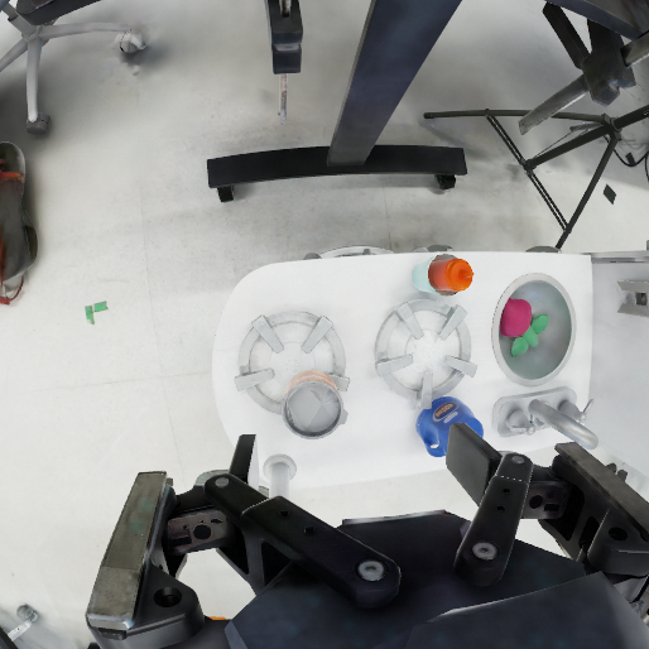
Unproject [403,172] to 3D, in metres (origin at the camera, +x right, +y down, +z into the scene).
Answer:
(0.187, -0.355, 0.809)

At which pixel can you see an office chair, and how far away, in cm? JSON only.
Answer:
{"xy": [125, 42], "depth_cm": 71.8}

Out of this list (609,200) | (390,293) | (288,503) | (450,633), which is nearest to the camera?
(450,633)

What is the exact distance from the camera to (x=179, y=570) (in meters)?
0.088

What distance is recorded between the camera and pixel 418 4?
25.7 centimetres

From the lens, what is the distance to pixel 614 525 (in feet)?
0.217

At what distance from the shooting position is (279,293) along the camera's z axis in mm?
447

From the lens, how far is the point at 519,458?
11.0cm

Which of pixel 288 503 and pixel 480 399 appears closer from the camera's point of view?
pixel 288 503

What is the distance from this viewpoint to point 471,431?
0.142 meters

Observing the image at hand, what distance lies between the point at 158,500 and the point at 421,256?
1.419 feet

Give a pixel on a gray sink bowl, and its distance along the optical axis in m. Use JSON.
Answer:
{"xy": [549, 302], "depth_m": 0.515}

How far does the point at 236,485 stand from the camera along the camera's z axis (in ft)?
0.328

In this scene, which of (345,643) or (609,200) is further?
(609,200)

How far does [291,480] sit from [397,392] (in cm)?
18.6

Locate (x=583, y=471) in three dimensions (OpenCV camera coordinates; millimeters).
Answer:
(84, 43, 92)

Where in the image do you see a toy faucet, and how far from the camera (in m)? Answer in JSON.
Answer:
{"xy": [589, 440], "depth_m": 0.329}

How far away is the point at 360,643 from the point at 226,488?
0.206ft

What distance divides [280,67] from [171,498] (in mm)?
253

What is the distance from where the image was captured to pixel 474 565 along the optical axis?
6.1cm

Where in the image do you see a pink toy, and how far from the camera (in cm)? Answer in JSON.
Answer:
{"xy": [523, 328], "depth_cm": 50.4}
